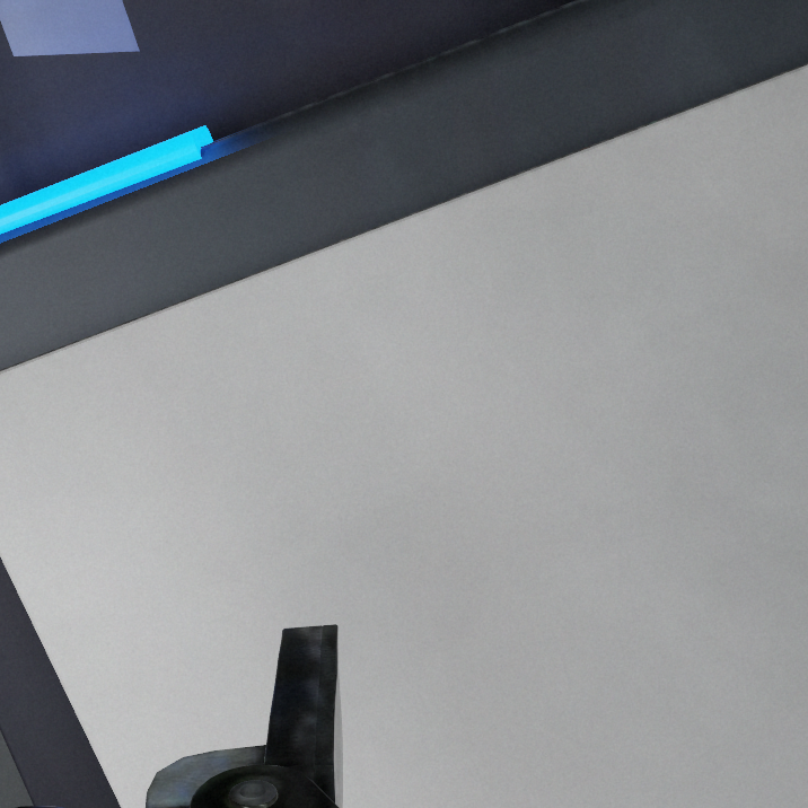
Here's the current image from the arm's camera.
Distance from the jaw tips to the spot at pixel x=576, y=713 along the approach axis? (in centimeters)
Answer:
11.0 cm
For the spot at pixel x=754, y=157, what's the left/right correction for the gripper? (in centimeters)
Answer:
right: 5.3 cm
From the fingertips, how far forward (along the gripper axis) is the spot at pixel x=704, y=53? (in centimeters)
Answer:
11.3 cm
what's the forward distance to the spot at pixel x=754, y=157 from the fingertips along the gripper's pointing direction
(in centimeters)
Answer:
11.1 cm
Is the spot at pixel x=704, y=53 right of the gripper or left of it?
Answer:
right
